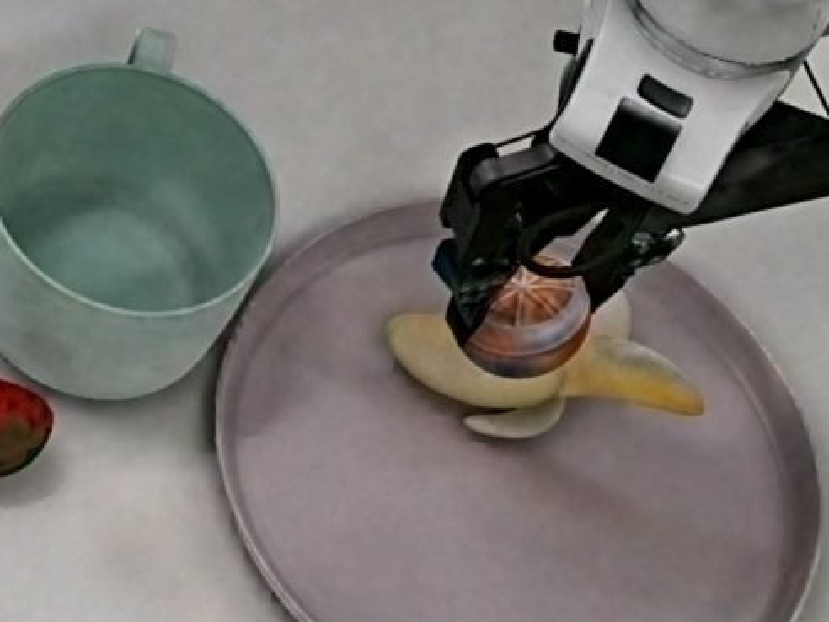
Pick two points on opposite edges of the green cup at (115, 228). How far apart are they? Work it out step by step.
Physical span ~ 13.3 cm
Opposite edges: (13, 99), (209, 347)
Span in the image = sqrt((209 - 13)**2 + (347 - 99)**2) = 316 px
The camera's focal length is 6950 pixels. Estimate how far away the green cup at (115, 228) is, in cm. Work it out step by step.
Depth = focal length * physical span / span in the image = 6950 * 13.3 / 316 = 292.5 cm
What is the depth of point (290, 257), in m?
2.988
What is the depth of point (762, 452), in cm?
301.3
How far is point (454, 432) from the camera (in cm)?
297.7
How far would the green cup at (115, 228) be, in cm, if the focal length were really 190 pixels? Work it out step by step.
Depth = focal length * physical span / span in the image = 190 * 13.3 / 316 = 8.0 cm
